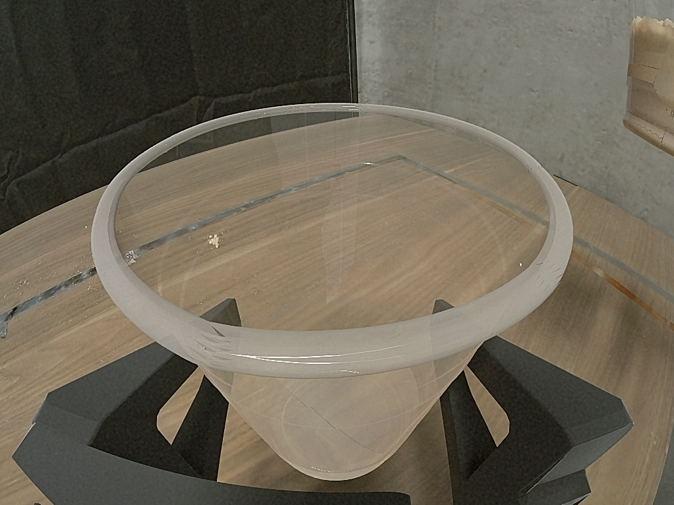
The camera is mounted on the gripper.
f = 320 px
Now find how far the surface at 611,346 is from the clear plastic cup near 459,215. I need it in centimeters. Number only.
24
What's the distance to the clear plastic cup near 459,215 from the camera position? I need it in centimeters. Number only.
9
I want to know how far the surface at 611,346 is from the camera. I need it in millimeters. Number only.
196
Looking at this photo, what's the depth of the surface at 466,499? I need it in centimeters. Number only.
7
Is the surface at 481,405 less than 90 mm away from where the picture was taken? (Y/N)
N.
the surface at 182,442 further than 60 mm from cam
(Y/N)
Y.
